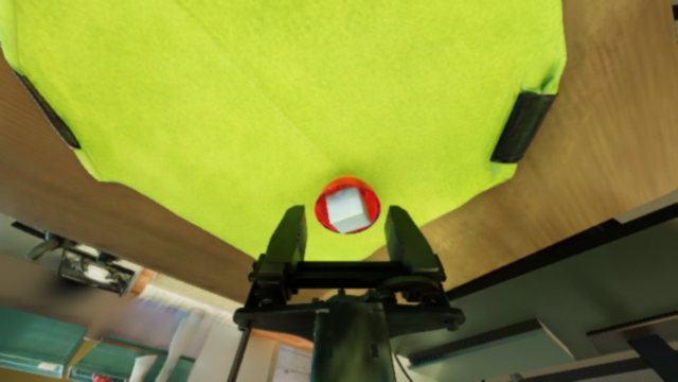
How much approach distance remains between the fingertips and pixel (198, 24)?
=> 0.036 metres.
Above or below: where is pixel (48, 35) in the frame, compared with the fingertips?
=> Above.
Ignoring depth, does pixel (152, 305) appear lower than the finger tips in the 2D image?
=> Yes.
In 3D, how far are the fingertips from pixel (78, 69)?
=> 0.184 metres.
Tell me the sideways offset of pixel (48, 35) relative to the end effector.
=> 0.163 metres left.
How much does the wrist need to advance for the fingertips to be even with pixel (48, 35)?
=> 0.036 metres.
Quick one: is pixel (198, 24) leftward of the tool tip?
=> Yes.
